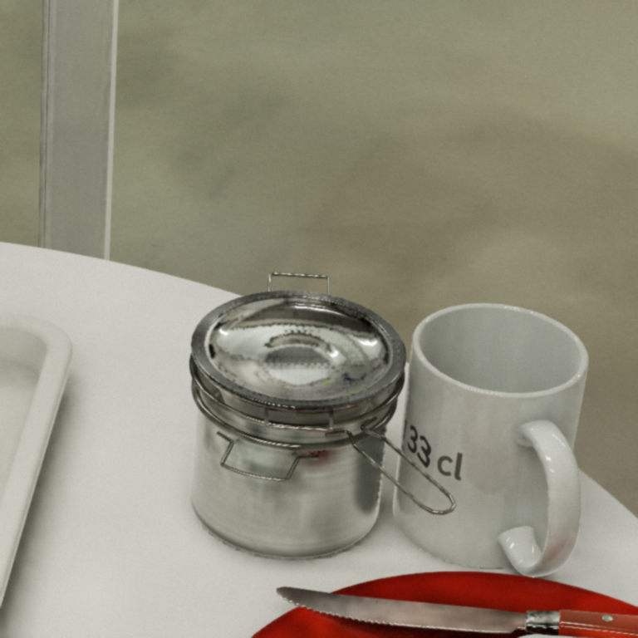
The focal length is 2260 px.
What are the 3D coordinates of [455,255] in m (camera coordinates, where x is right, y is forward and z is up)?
(0.170, 2.807, 0.079)

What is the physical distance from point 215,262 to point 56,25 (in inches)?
29.04

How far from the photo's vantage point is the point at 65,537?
1.05 meters

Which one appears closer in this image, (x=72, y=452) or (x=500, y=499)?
(x=500, y=499)

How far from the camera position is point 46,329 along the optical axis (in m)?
1.14

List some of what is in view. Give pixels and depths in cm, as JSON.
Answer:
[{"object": "white mug", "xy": [473, 419], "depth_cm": 101.4}, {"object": "red handled utensil", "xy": [429, 616], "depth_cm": 98.0}, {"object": "steel saucepan", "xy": [211, 398], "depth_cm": 101.8}, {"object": "canister", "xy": [313, 499], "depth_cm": 103.1}]

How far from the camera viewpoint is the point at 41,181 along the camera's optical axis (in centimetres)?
212.5

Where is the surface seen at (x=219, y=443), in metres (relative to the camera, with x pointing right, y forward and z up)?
(-0.045, 1.031, -0.057)

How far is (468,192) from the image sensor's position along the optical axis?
2953mm

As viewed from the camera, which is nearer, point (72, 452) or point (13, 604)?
point (13, 604)

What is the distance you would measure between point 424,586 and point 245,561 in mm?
91

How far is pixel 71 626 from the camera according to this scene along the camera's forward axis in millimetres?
995

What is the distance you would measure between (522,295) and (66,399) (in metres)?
1.64

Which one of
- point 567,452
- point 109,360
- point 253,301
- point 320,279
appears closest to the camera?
point 567,452

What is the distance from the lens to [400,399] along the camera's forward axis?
1.17m

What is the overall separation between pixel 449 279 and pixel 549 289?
4.80 inches

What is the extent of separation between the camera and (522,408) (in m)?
1.01

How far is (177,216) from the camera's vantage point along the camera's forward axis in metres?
2.83
